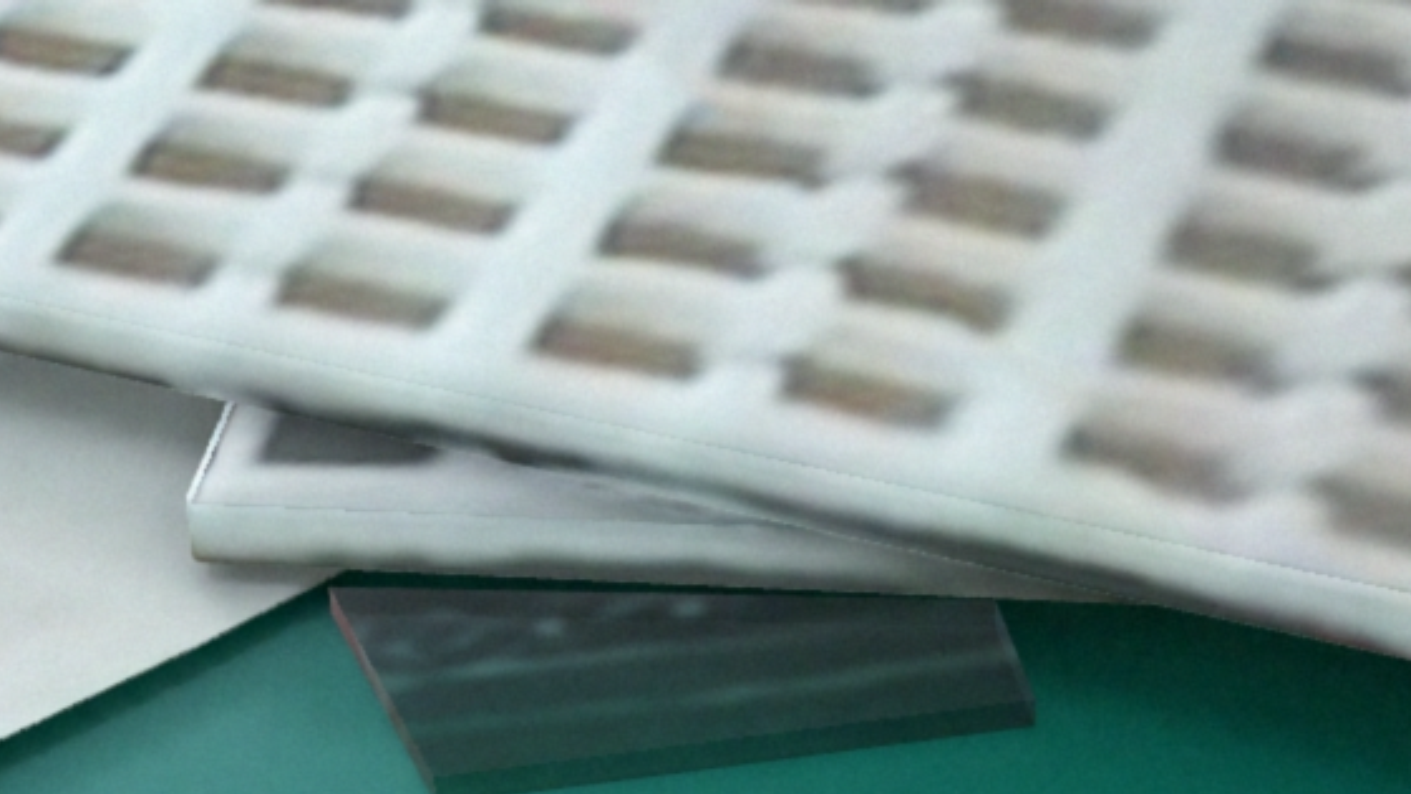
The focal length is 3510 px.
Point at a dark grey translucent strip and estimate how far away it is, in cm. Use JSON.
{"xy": [817, 671], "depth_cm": 52.1}
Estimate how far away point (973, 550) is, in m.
0.502
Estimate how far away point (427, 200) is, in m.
0.565
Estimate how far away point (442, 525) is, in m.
0.528
